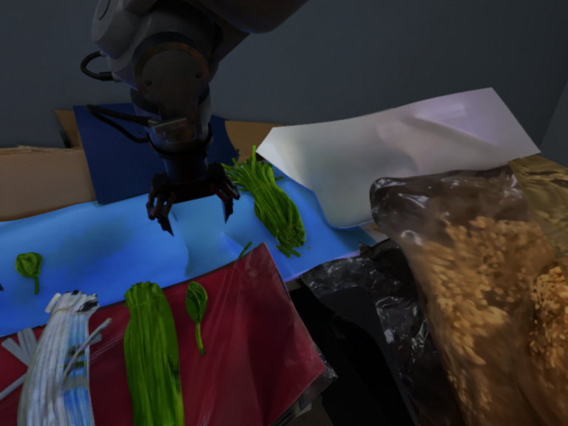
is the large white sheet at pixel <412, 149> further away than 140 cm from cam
no
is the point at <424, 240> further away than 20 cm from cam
yes
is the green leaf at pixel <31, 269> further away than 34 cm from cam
yes
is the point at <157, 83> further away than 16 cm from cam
yes
